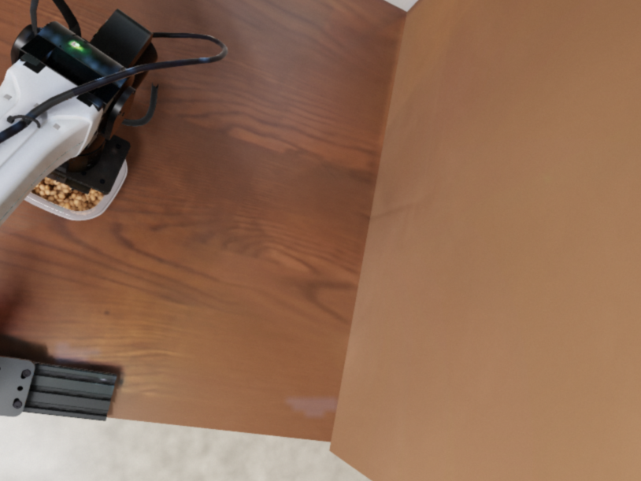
I'd like the distance from the camera to the clear plastic container at (100, 209). Measure in millimeters. Just the number.
Answer: 664
So how far away from us is the spot at (294, 273) in this picture? Measure in millimeters. Just the number.
Answer: 851
What's the range from the camera to the spot at (102, 190)? Measure in millimeters. Just the number.
Answer: 558
Estimate the extra distance from the camera to the spot at (405, 66) compared with the spot at (83, 313). Measure in millimeters. Just the number.
Answer: 231
Of the spot at (546, 271) and the spot at (95, 109), which is a longer way from the camera?
Answer: spot at (546, 271)
Measure how far the clear plastic container at (100, 209) and the spot at (294, 273) are from each other. Measure in millimeters. Just the number.
Answer: 320
Estimate the camera's range to the spot at (608, 194). Measure in millimeters. Just the number.
Answer: 468
